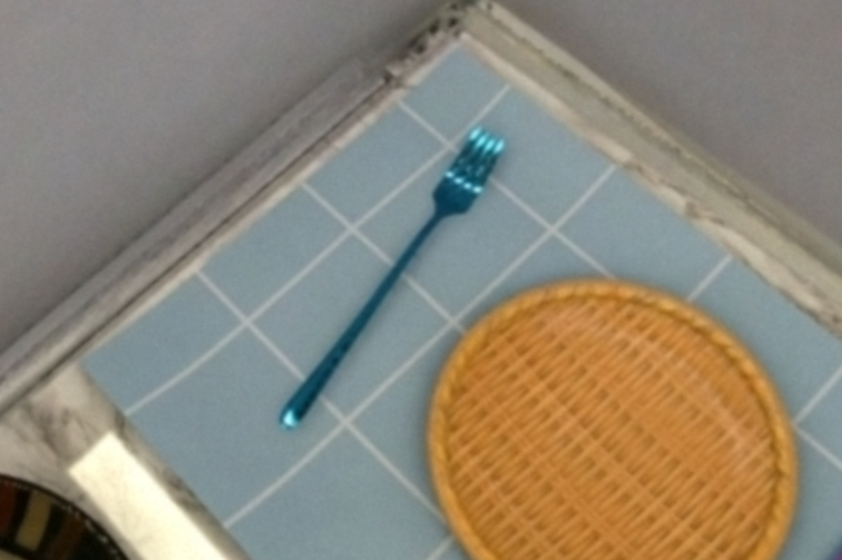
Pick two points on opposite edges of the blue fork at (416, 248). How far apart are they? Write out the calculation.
Actual span ≈ 20.8 cm
Edge pixels: (295, 425), (495, 135)
Span in pixels = sqrt((495 - 295)^2 + (425 - 135)^2) = 352 px
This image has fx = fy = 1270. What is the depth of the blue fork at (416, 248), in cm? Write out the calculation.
Depth = focal length * actual span / span in pixels = 1270 * 20.8 / 352 = 75.0 cm
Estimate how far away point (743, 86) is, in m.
0.70
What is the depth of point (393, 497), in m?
0.66
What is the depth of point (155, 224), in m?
0.78
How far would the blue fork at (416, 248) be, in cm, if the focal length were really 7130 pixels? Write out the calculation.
Depth = focal length * actual span / span in pixels = 7130 * 20.8 / 352 = 421.3 cm
